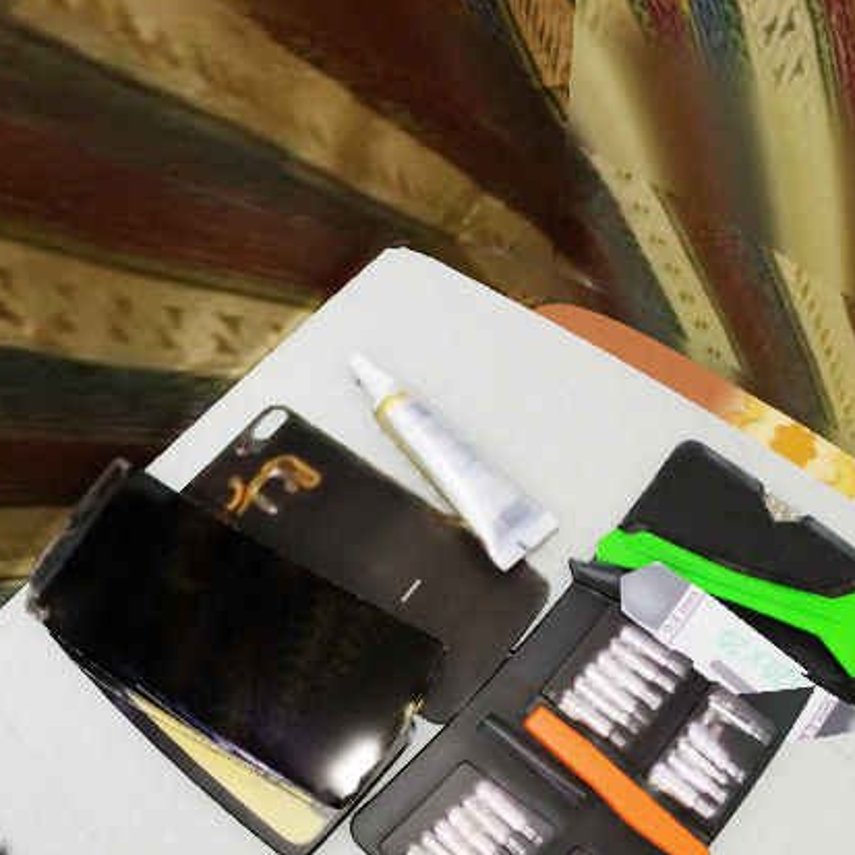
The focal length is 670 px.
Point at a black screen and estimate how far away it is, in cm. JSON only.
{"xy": [292, 686], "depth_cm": 21.1}
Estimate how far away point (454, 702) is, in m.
0.209
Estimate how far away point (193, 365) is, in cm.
28.7
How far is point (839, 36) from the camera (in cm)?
26.4
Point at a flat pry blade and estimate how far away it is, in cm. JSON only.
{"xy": [682, 630], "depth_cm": 20.7}
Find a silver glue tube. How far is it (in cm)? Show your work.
Pixel: (450, 473)
Edge pixels: (381, 394), (532, 546)
Size in the image = √((532 − 381)² + (546 − 394)²) = 214 px
True size ≈ 8.4 cm
Depth = focal length × true size ÷ size in the image = 670 × 8.4 ÷ 214 = 26.3 cm
